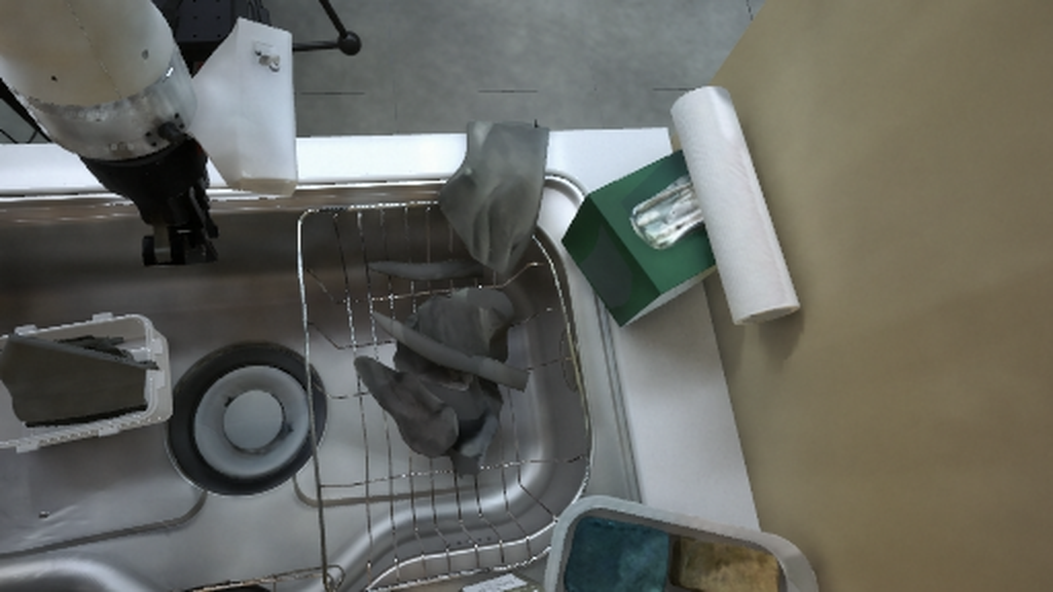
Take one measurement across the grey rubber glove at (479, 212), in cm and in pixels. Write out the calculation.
Actual size ≈ 11.8 cm
Opposite edges: (442, 186), (527, 246)
Size in pixels = √((527 - 442)² + (246 - 186)²) = 104 px
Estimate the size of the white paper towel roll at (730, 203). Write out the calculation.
Actual size ≈ 22.1 cm
Opposite edges: (693, 90), (768, 320)
Size in pixels = √((768 - 693)² + (320 - 90)²) = 242 px
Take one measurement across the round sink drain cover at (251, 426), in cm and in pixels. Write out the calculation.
Actual size ≈ 14.4 cm
Opposite edges: (251, 365), (251, 478)
Size in pixels = 478 - 365 = 113 px
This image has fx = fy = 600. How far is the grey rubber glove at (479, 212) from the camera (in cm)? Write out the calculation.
Depth = focal length · actual size / size in pixels = 600 · 11.8 / 104 = 68.1 cm
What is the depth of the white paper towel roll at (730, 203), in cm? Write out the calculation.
Depth = focal length · actual size / size in pixels = 600 · 22.1 / 242 = 54.8 cm
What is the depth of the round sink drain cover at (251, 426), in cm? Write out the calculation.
Depth = focal length · actual size / size in pixels = 600 · 14.4 / 113 = 76.5 cm
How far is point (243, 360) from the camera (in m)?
0.784
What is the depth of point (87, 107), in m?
0.319
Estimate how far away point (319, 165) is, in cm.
65.6
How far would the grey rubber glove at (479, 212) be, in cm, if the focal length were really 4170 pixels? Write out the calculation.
Depth = focal length · actual size / size in pixels = 4170 · 11.8 / 104 = 473.1 cm
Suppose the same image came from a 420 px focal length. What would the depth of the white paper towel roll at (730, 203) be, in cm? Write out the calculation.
Depth = focal length · actual size / size in pixels = 420 · 22.1 / 242 = 38.4 cm
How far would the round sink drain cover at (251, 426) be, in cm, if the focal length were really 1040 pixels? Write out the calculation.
Depth = focal length · actual size / size in pixels = 1040 · 14.4 / 113 = 132.5 cm
